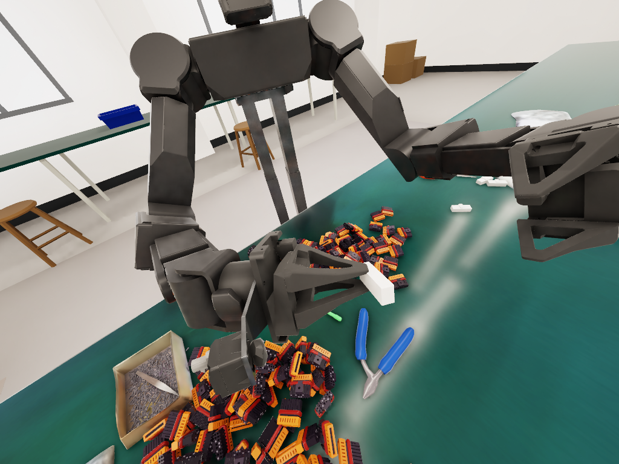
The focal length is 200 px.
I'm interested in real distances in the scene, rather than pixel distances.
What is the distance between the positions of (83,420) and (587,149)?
0.783 m

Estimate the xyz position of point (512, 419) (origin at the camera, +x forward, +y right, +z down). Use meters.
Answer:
(0.295, 0.292, 0.270)

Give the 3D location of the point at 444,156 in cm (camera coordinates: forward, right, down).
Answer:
(39.5, 26.1, -14.7)

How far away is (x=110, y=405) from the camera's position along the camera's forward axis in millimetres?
384

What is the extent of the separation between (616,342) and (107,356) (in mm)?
963

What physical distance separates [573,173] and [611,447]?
0.388 metres

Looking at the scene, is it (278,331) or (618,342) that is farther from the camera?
(618,342)

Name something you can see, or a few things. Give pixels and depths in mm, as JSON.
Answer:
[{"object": "white block", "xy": [378, 281], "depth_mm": 178}]

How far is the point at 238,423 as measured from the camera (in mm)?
315

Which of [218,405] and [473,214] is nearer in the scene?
[218,405]

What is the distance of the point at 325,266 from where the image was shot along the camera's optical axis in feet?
1.635

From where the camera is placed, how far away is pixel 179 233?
1.175ft

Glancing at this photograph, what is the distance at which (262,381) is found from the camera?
0.325 m

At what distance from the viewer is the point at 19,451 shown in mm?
355

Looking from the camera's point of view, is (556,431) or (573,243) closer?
(573,243)

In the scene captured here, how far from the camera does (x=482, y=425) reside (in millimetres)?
295

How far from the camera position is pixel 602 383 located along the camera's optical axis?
0.307 m

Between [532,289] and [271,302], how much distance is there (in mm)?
542
